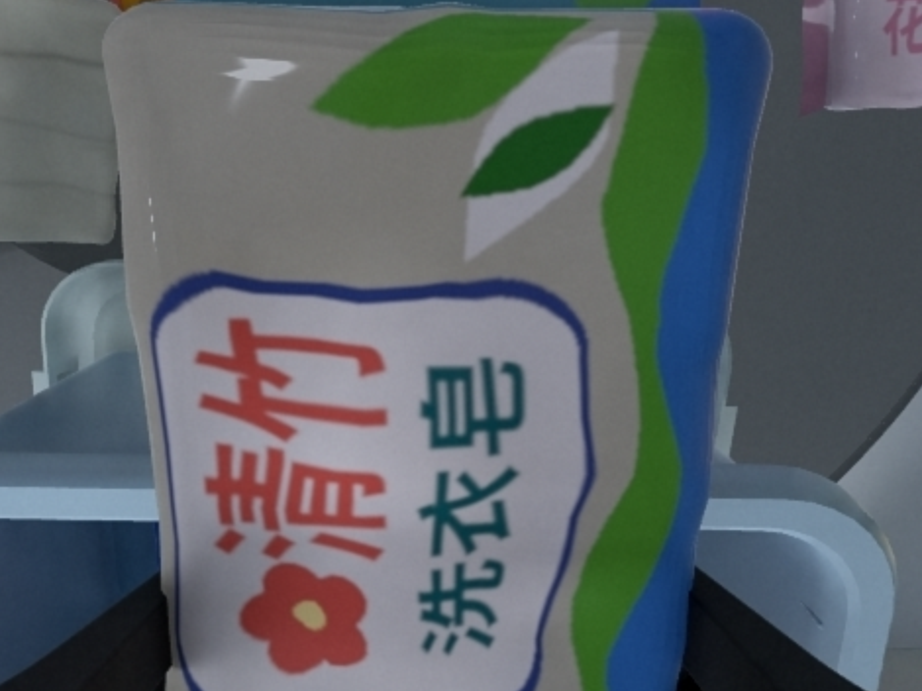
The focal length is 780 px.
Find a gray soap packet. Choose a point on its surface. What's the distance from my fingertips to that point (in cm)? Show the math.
Where the fingertips would meet: at (426, 586), depth ≈ 11.1 cm
Gray soap packet: at (356, 379), depth ≈ 8.3 cm
Forward = object depth − fingertip depth = 8.3 − 11.1 = -2.8 cm
Right of the fingertips ≈ -0.8 cm
Down from the fingertips ≈ -3.2 cm
Total distance = √(forward² + right² + down²) = √((-2.8)² + (-0.8)² + (-3.2)²) = 4.3 cm
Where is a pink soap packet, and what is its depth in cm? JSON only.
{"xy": [868, 42], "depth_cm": 29.2}
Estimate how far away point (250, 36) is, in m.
0.073
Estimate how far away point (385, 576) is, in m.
0.089
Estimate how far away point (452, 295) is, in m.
0.081
